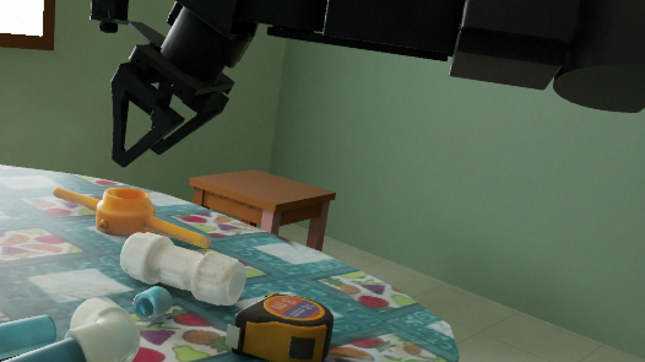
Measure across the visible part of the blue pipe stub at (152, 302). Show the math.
Real size ~ 2.8 cm
Opposite edges: (135, 312), (170, 294)
Size in the image = sqrt((170 - 135)**2 + (312 - 294)**2) = 39 px
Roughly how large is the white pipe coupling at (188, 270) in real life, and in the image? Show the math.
Real size ~ 10.4 cm
Opposite edges: (121, 250), (243, 286)
Size in the image = sqrt((243 - 121)**2 + (286 - 250)**2) = 127 px
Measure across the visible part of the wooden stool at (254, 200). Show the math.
Real size ~ 48.7 cm
Opposite edges: (190, 182), (326, 221)
Size in the image = sqrt((326 - 190)**2 + (221 - 182)**2) = 141 px
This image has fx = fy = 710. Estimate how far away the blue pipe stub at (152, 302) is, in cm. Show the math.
Distance from the camera = focal length * real size / size in the image = 710 * 2.8 / 39 = 51.0 cm
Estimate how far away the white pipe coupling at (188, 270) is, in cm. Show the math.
Distance from the camera = focal length * real size / size in the image = 710 * 10.4 / 127 = 58.1 cm
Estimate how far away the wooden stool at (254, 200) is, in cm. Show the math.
Distance from the camera = focal length * real size / size in the image = 710 * 48.7 / 141 = 245.2 cm
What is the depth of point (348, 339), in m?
0.524
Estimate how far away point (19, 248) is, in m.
0.621
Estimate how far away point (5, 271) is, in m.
0.566
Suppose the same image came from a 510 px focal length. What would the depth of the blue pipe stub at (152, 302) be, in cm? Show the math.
Distance from the camera = focal length * real size / size in the image = 510 * 2.8 / 39 = 36.6 cm
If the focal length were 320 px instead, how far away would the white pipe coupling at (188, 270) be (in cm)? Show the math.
Distance from the camera = focal length * real size / size in the image = 320 * 10.4 / 127 = 26.2 cm
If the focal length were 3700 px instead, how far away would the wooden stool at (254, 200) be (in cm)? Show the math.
Distance from the camera = focal length * real size / size in the image = 3700 * 48.7 / 141 = 1277.9 cm
